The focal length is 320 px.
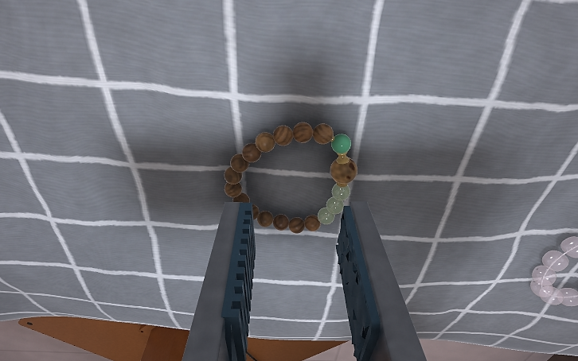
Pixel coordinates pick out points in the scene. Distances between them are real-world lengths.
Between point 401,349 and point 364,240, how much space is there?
31 mm

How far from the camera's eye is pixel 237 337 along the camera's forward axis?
78 millimetres

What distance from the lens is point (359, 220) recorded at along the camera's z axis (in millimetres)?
99

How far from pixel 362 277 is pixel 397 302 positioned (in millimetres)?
10

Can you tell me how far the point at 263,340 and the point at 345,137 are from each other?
73.9cm

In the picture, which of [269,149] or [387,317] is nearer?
[387,317]

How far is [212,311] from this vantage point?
0.241 feet

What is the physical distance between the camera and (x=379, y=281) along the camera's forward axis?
0.081 metres

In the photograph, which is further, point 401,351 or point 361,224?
point 361,224

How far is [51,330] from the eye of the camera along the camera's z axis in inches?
28.32

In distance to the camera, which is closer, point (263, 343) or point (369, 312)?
point (369, 312)

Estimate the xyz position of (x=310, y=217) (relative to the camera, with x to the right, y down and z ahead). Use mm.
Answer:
(11, 18, 156)

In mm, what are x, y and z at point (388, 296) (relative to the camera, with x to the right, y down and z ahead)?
(24, 28, 77)

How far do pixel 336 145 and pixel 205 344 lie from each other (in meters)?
0.085

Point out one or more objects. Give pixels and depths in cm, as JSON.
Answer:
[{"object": "brown bead bracelet", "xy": [281, 135], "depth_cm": 12.4}, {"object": "pale pink bead bracelet", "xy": [576, 245], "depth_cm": 17.3}]

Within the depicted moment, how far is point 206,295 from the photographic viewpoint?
0.077 metres

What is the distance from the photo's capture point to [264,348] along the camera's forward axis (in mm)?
770

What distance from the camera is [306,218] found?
15.7 cm
